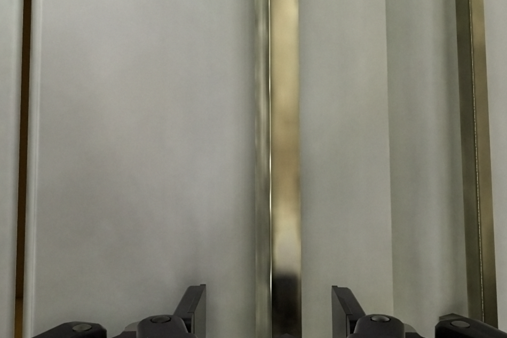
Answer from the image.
Let me know the depth of pixel column 338, row 78. Report lengths in cm. Roughly is fine. Don't use digits.
Answer: Twenty-four centimetres
Let me know the depth of pixel column 171, row 100. Report lengths in cm. Roughly is fine. Don't use digits.
Answer: Twenty centimetres
Let me know the depth of pixel column 218, row 169. Report lengths in cm. Roughly is fine. Don't use digits.
Answer: Twenty-one centimetres
Give the horizontal offset in the image from the fingertips to pixel column 218, row 169. Report lengths in cm. Roughly is fine. Don't use digits.
Answer: Left two centimetres
If I wanted my jaws lined up with pixel column 338, row 78, how far would I slide sideways, in cm? Roughly is fine. Don't use digits.
Answer: Right three centimetres
Whether pixel column 171, row 100 is to the gripper's right. Answer yes or no.
Answer: No
Please report the up or down distance, in the wrist camera image, between the gripper's pointing line and pixel column 338, row 78. Report lengths in cm. Roughly is fine. Don't use digits.
Answer: Up nine centimetres
